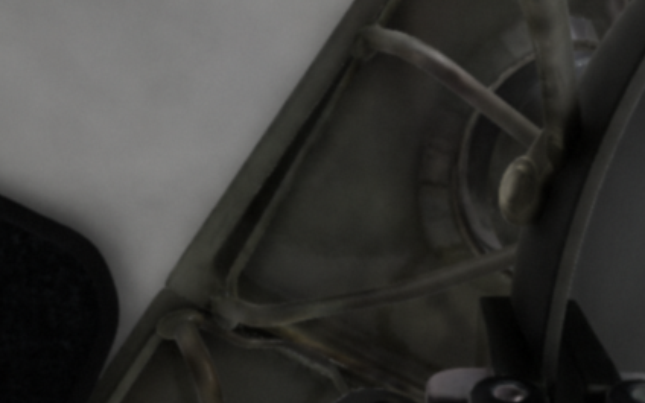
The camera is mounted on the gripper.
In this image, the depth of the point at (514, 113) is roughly 25cm.
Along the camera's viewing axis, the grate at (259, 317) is 25cm out.
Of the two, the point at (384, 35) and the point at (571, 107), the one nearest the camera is the point at (571, 107).
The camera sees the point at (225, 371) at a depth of 31cm.
